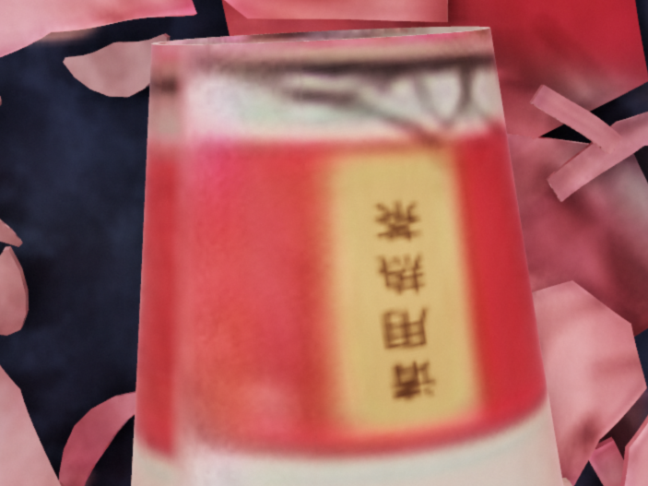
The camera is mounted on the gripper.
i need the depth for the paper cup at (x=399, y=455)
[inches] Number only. 7.6
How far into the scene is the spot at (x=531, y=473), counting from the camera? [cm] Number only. 20.8
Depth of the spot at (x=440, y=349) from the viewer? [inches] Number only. 7.7
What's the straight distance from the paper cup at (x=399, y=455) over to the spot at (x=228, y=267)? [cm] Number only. 3.7
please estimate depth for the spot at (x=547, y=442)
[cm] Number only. 21.4
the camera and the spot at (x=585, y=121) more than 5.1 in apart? Yes
